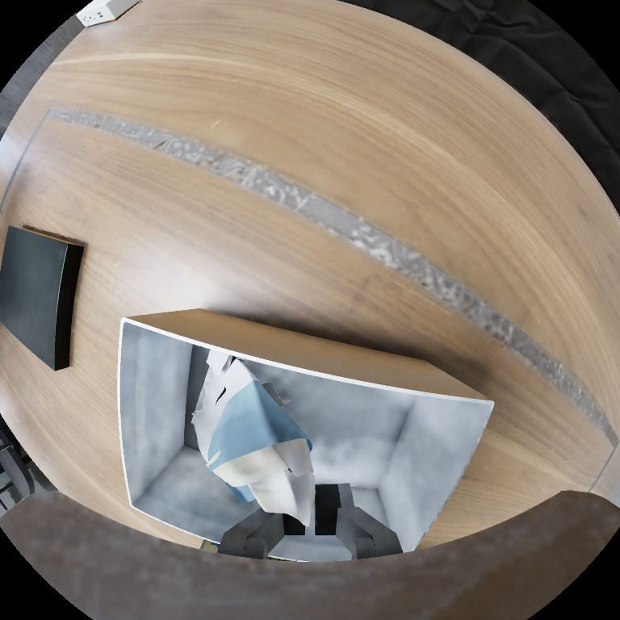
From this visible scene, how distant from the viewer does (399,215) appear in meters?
0.158

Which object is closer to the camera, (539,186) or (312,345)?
(312,345)

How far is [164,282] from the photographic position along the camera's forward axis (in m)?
0.163

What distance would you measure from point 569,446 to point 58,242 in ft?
1.854

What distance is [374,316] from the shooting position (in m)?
0.162

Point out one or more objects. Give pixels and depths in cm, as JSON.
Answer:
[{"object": "tissue", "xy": [242, 431], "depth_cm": 8.0}, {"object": "black lid", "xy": [42, 275], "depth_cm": 14.3}]

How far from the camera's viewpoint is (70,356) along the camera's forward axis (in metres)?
0.167

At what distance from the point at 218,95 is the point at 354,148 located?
12.4 cm

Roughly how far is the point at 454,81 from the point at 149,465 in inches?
15.07

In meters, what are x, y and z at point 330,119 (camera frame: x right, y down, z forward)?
(0.015, -0.140, 0.155)

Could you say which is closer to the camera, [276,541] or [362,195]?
[276,541]

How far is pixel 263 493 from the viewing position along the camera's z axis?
0.068 m

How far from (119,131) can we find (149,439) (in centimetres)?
25.7

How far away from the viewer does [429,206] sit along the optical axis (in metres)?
0.158

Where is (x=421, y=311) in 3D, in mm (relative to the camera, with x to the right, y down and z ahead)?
(73, 1, 161)

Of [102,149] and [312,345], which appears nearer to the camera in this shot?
[312,345]

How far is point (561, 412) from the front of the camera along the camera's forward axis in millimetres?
164

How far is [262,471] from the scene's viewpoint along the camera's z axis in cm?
7.1
